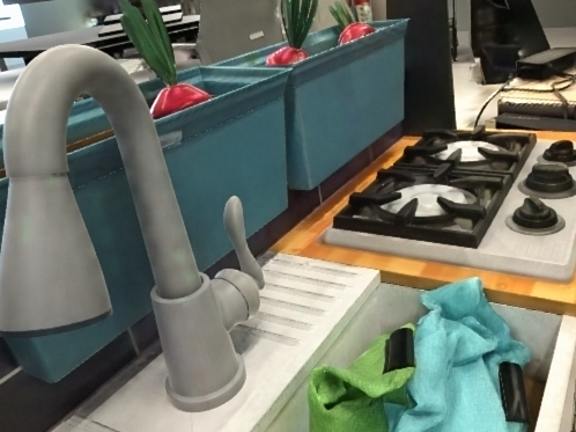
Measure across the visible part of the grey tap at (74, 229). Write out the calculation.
Actual span: about 9.8 cm
Endpoints: (26, 66), (102, 320)
Span in pixels = sqrt((102 - 26)^2 + (320 - 66)^2) = 265 px
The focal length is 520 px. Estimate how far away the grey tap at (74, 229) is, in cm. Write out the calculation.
Depth = focal length * actual span / span in pixels = 520 * 9.8 / 265 = 19.2 cm
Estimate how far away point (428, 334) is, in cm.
37.2
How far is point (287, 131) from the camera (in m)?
0.469
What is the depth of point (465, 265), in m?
0.436
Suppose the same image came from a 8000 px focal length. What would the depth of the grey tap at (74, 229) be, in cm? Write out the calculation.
Depth = focal length * actual span / span in pixels = 8000 * 9.8 / 265 = 295.8 cm
